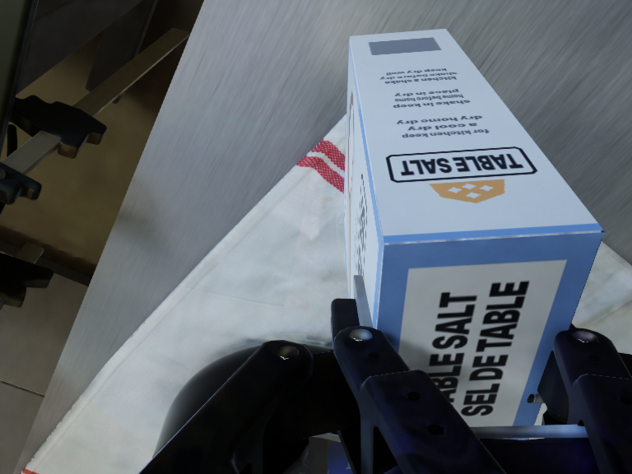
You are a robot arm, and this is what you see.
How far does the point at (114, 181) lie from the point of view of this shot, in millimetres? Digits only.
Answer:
1385
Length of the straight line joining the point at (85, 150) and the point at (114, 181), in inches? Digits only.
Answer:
4.1
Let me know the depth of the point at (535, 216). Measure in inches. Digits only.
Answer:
4.5
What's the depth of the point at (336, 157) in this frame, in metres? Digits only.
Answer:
0.370
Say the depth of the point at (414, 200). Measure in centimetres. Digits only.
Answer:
12.3
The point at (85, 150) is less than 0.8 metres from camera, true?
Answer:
nope
